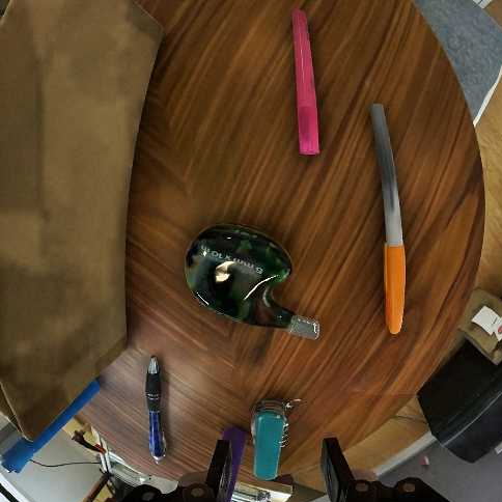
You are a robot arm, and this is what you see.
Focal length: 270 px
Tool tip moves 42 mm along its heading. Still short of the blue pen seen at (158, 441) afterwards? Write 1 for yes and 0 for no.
1
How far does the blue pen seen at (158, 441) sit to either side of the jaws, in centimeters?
Left: 10.0 cm
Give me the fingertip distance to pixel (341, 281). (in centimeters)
Around 10.1 cm
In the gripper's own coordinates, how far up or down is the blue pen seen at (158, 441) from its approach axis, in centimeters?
Down: 5.2 cm
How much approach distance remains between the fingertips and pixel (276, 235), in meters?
Around 0.019 m
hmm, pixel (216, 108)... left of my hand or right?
Left
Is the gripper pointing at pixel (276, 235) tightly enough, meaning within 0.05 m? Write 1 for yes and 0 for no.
0
